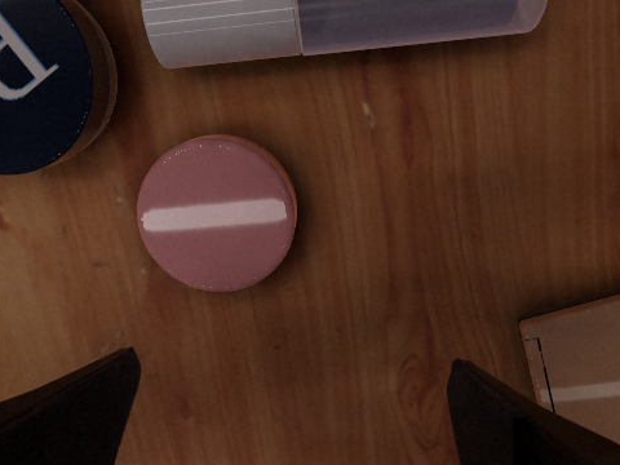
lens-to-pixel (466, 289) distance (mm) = 204
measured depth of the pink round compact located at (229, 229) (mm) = 181
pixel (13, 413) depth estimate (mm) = 94
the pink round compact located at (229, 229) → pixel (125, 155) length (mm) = 50
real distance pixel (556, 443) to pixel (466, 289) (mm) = 118
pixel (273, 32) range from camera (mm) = 154
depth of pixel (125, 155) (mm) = 193
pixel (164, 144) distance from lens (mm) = 192
